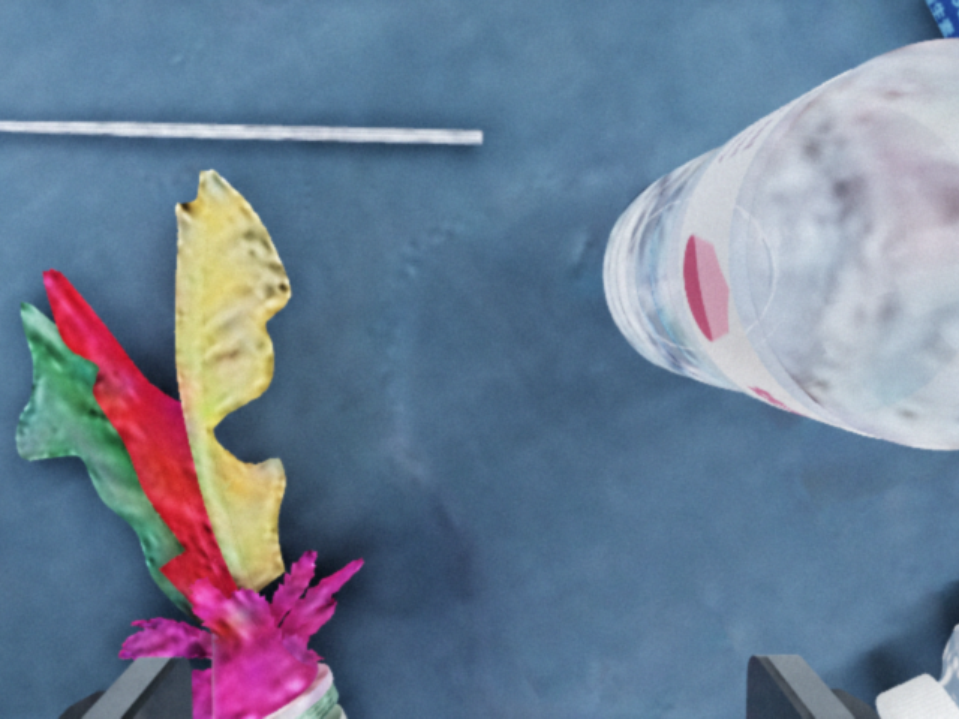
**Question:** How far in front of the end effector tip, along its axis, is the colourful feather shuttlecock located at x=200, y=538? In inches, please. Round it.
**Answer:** Roughly 6 inches ahead of the tips.

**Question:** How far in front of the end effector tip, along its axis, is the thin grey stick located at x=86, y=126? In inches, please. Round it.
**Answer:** Roughly 6 inches ahead of the tips.

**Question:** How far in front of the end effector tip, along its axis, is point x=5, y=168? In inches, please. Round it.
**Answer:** Roughly 7 inches ahead of the tips.

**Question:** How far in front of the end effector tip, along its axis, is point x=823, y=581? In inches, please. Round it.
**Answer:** Roughly 6 inches ahead of the tips.

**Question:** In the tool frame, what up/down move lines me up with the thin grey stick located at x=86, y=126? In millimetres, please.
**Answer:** Go 119 millimetres up.

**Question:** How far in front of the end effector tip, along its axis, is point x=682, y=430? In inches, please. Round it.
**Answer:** Roughly 6 inches ahead of the tips.

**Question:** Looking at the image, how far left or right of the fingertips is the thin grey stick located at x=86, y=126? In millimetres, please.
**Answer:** My estimate is 128 millimetres left.

